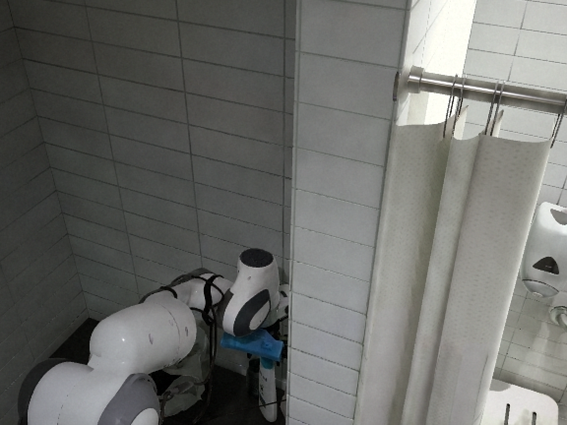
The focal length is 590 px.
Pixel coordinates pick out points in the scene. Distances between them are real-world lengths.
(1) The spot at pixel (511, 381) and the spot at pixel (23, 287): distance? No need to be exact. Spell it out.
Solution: six feet
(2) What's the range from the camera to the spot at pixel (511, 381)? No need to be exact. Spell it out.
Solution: seven feet
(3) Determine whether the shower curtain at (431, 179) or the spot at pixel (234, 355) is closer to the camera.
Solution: the shower curtain at (431, 179)
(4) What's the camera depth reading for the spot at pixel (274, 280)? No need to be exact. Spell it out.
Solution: four feet
